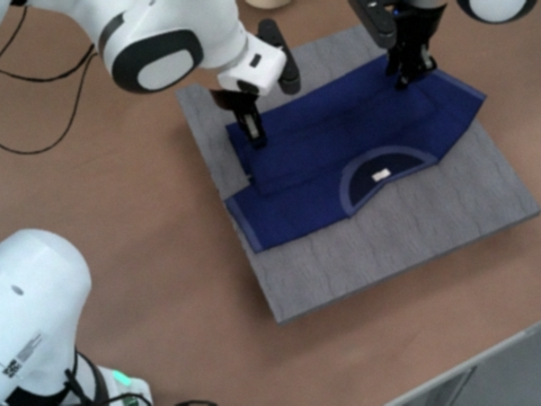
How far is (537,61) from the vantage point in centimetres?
124.6

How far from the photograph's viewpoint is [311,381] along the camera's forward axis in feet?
3.211

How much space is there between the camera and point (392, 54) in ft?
3.570

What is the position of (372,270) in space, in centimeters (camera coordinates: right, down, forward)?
(14.8, 9.7, 97.7)

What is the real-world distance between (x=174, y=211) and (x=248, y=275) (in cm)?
17.6

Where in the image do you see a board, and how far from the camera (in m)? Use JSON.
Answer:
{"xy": [360, 253], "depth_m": 0.992}

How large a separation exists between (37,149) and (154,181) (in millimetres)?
231

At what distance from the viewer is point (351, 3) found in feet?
3.265

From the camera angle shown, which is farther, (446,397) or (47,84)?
(47,84)

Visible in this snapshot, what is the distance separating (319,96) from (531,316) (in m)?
0.484

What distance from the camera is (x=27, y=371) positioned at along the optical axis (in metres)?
0.656

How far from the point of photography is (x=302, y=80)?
3.817 ft

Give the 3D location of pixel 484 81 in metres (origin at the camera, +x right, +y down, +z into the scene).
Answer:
(0.393, -0.223, 1.231)

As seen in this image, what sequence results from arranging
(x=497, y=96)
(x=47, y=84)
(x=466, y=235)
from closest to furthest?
(x=466, y=235) < (x=497, y=96) < (x=47, y=84)

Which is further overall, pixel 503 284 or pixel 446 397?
pixel 446 397

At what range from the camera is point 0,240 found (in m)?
1.135

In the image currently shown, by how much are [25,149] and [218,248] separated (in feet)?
1.357

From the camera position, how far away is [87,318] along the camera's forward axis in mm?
1054
